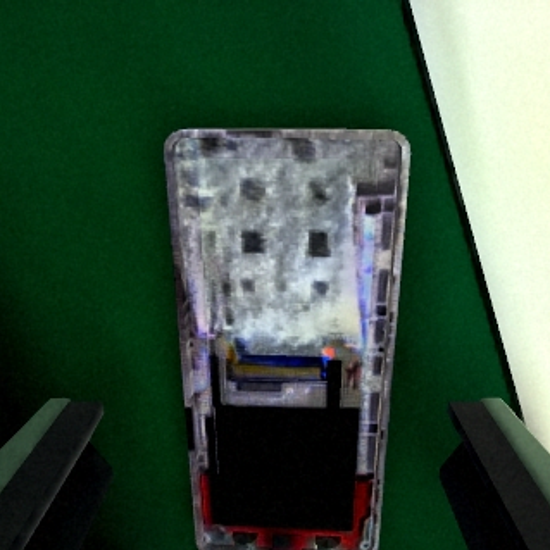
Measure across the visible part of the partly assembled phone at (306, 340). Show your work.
Actual size ≈ 5.7 cm
Edges: (179, 340), (394, 340)
Size in the image = 394 - 179 = 215 px
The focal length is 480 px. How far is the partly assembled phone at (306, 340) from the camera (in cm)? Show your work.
Depth = focal length · actual size / size in the image = 480 · 5.7 / 215 = 12.7 cm
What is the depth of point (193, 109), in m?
0.12
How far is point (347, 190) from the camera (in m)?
0.12
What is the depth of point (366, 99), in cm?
11.7
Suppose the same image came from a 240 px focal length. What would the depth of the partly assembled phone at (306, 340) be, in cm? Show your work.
Depth = focal length · actual size / size in the image = 240 · 5.7 / 215 = 6.4 cm
